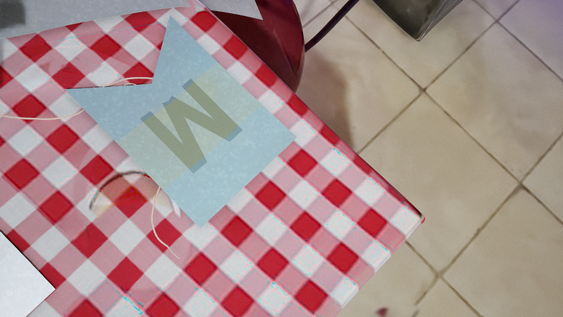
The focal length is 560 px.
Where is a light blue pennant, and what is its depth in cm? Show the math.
Pixel: (186, 117)
Edges: (133, 159), (225, 69)
Size in the image = sqrt((225 - 133)^2 + (159 - 69)^2) = 129 px
Real size ≈ 11.0 cm
Distance = focal length * real size / size in the image = 560 * 11.0 / 129 = 47.8 cm
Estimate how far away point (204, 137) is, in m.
0.460
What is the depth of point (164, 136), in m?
0.454
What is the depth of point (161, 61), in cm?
47.6
